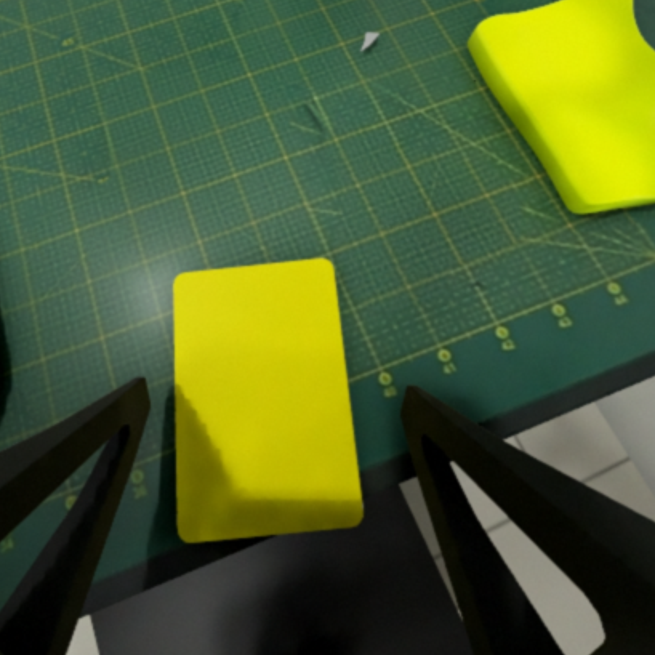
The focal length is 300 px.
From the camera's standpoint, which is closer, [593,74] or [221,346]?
[221,346]

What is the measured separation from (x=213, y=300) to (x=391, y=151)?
10.6cm

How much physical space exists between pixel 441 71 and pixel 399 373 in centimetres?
14.8

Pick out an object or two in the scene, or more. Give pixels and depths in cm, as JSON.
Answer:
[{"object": "flat yellow rectangle", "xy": [282, 471], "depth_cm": 11.7}, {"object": "neon yellow cloth", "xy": [559, 84], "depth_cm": 14.4}]

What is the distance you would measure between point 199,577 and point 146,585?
616mm

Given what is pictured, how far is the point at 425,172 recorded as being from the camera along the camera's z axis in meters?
0.139

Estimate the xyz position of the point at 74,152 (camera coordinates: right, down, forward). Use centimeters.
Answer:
(-12.2, -8.4, 10.6)

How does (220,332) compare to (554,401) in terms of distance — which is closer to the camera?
(220,332)

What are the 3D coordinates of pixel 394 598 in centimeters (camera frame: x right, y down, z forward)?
(8.9, 45.2, 65.7)

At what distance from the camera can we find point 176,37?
0.118 meters

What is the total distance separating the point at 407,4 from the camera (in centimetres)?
14.3

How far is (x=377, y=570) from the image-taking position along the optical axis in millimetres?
652

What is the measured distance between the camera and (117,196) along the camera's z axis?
0.362 ft

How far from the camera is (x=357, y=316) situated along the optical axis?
0.424 ft

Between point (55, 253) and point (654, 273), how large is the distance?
0.834 ft

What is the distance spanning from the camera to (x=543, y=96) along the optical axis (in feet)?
0.459

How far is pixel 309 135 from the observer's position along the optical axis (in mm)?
129

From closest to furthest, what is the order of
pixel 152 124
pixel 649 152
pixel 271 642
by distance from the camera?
pixel 152 124 → pixel 649 152 → pixel 271 642
